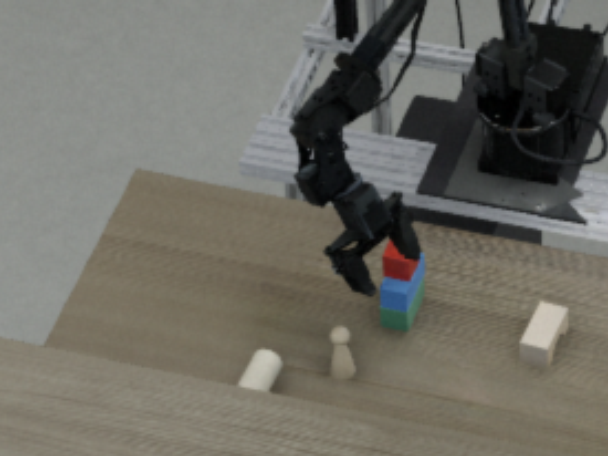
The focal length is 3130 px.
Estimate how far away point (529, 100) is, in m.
3.237
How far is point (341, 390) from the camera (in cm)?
316.0
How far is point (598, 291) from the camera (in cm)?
320.2
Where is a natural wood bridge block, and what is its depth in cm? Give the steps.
Location: (551, 328)
Opposite edges: (529, 364), (558, 305)
Size in pixels = √((558 - 529)² + (364 - 305)²) = 66 px
Real size ≈ 6.9 cm
Depth = focal length · real size / size in pixels = 3130 · 6.9 / 66 = 327.2 cm
